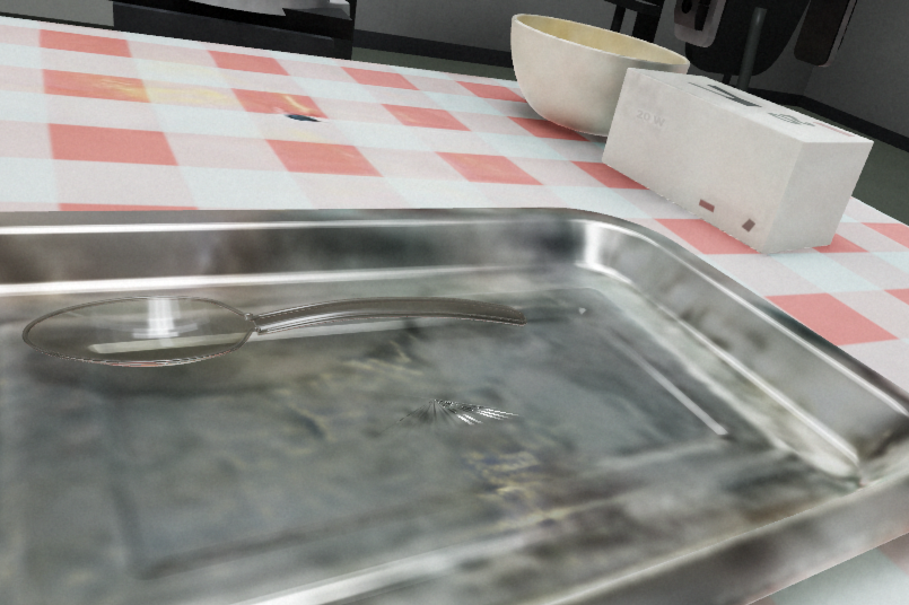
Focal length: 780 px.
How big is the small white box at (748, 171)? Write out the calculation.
Physical size ≈ 13.2 cm
Edge pixels: (613, 119), (845, 208)
Apparent size = √((845 - 613)² + (208 - 119)²) = 248 px
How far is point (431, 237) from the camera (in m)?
0.260
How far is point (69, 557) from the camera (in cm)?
13.0
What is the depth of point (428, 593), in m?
0.142
